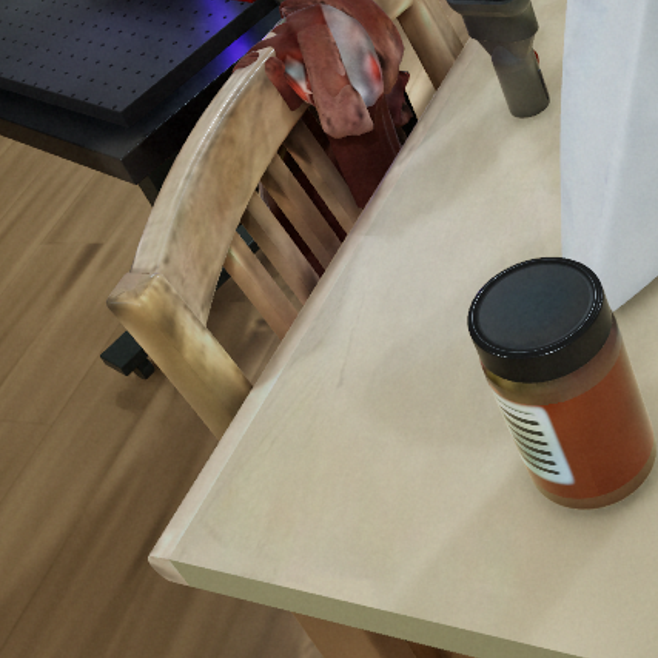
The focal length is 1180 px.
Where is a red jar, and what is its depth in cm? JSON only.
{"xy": [595, 439], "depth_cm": 61.0}
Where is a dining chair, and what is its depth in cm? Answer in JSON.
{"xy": [162, 310], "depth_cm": 77.8}
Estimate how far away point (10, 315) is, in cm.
234.6
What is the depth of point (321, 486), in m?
0.728
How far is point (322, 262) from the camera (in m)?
0.994
